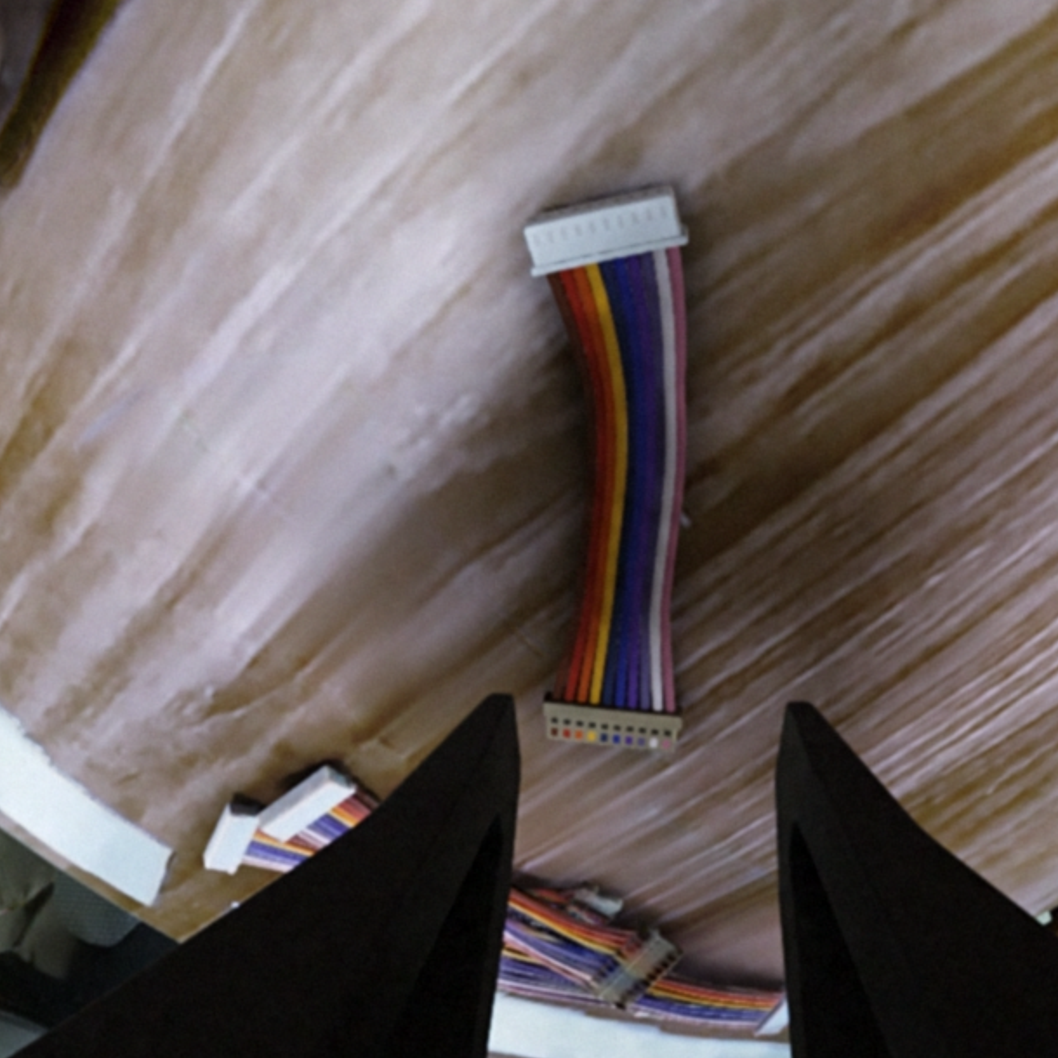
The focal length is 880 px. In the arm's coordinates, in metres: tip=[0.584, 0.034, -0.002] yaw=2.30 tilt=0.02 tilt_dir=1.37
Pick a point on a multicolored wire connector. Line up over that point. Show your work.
Multicolored wire connector: pixel (647, 412)
Spot straight below the gripper: (651, 532)
Error right in the image ≈ -0.001 m
Error up in the image ≈ 0.023 m
Image right, in the arm's axes = (cos(yaw), sin(yaw)) = (cos(2.30), sin(2.30)) = (-0.666, 0.746)
Image up, in the arm's axes = (-sin(yaw), cos(yaw)) = (-0.746, -0.666)
Move = error right * image right + error up * image up = -0.001 * (-0.666, 0.746) + 0.023 * (-0.746, -0.666) = (-0.016, -0.016) m
New position = tip + move = (0.584, 0.034) + (-0.016, -0.016) = (0.568, 0.018) m
Length of the move = sqrt((-0.016)^2 + (-0.016)^2) = 0.023 m
Lined up before the move (within 0.02 m)? 0.023 >= 0.02, so no
